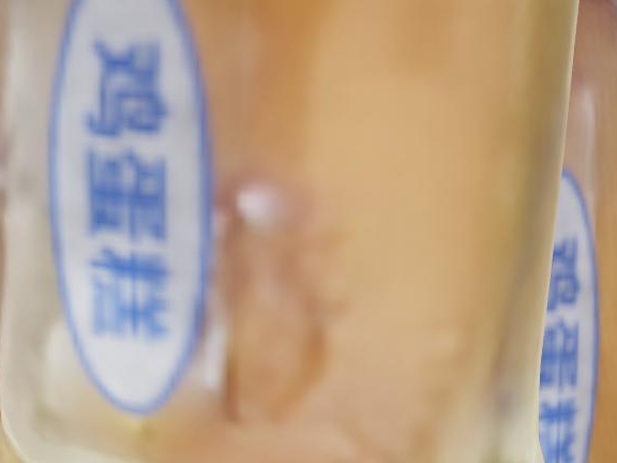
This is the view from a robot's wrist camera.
Distance of the spot at (482, 116) from the lens, in centimeters? A rough figure will do. Leave out the unit.
11

Depth comparison between the spot at (553, 415) and the spot at (95, 114): which is farther?
spot at (553, 415)

Distance of the spot at (545, 172) from the lens, in centimeters? A rough figure will do. Leave out the unit.
11

Find the distance between the spot at (95, 114) and the spot at (329, 36). Report lengths in centimeters. A rough figure will do. Leave out the unit.
3

